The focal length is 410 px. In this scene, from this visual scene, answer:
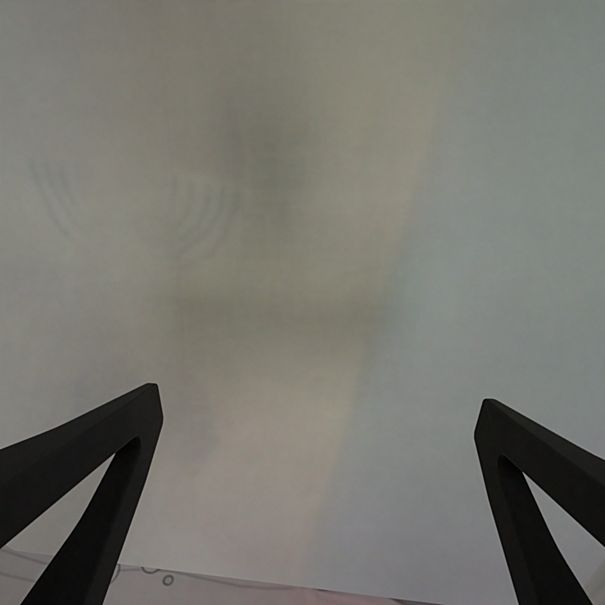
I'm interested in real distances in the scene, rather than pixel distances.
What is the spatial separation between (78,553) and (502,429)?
10.0 centimetres

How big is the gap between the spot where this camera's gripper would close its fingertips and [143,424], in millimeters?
46

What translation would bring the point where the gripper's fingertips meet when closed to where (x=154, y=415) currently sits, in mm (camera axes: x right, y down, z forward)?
(-45, 1, -3)

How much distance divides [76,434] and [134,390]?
0.027 m

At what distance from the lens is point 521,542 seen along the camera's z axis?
9.0 centimetres

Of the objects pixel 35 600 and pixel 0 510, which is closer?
pixel 0 510

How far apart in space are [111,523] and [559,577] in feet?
0.321

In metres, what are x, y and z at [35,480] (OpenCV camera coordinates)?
(-0.044, 0.029, 0.067)

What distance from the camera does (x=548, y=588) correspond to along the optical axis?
0.277 feet

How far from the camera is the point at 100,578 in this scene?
0.292 ft

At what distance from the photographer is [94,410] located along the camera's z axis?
9.1 centimetres

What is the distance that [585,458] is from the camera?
0.076 meters

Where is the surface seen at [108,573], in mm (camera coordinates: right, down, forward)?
(-44, 61, 92)

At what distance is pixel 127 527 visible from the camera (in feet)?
0.327

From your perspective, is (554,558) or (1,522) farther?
(554,558)

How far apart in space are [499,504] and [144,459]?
0.294 ft

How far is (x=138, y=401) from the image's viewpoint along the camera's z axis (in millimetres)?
101

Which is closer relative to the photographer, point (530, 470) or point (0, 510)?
point (0, 510)

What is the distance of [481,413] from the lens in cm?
11.1

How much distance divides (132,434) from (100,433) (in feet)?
0.047

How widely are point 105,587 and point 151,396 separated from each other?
0.139 feet

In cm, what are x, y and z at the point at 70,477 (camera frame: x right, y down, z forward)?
(-4.3, 3.3, 7.6)

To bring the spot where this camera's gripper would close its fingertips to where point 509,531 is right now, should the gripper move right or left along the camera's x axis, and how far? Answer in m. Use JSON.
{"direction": "right", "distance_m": 0.044}

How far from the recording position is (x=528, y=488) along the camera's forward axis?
0.098 m
